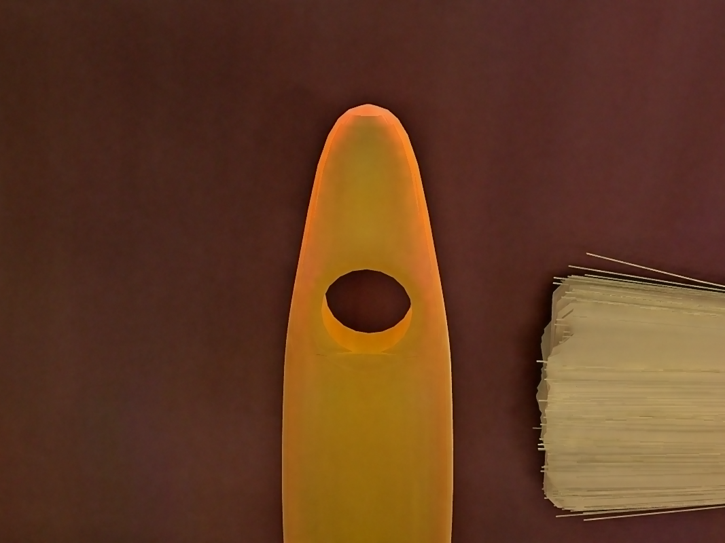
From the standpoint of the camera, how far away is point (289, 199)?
108 mm

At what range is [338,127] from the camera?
79mm

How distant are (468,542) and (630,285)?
1.64 inches

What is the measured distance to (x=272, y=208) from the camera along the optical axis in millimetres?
108

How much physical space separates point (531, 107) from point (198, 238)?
0.04m

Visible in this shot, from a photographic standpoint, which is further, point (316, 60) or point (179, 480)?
point (179, 480)

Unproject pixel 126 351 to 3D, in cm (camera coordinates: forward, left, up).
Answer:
(11.6, 2.8, -1.0)

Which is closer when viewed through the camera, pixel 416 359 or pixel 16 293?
pixel 416 359

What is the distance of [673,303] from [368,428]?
0.131ft

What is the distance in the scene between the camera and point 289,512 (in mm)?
91

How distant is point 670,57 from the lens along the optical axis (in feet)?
0.33

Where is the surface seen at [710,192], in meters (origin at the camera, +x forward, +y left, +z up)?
(0.108, -0.039, 0.009)

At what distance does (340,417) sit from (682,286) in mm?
48

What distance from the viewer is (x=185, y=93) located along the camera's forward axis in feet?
0.34

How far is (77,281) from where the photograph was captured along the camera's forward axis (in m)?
0.11

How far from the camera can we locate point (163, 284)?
11.2 cm
